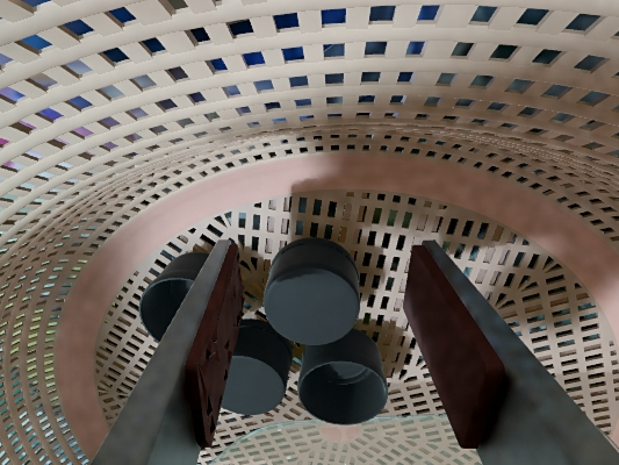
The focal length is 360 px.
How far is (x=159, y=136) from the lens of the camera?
0.065m

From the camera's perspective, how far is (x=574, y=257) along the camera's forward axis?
0.407 ft

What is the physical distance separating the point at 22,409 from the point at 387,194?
17.9 centimetres

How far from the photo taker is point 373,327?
0.143 meters

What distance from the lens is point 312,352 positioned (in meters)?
0.135

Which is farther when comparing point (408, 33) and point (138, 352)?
point (138, 352)

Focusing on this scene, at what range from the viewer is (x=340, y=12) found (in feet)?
0.263

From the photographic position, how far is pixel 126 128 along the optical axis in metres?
0.060

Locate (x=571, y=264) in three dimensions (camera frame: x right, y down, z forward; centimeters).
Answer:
(9.0, 1.1, 12.5)

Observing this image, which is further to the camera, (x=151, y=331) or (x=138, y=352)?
(x=138, y=352)

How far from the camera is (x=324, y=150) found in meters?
0.107

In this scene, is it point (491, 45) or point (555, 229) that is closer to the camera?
point (491, 45)

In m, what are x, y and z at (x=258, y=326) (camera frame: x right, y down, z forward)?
(-0.020, 0.037, 0.141)

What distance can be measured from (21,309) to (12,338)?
0.60 inches

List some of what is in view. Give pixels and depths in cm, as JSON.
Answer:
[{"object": "black cap", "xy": [308, 276], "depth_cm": 11.1}, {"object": "pink colander", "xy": [83, 337], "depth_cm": 15.3}]

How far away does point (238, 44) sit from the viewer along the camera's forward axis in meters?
0.045

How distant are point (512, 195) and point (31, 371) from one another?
0.198 meters

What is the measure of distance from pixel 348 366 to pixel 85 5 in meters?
0.145
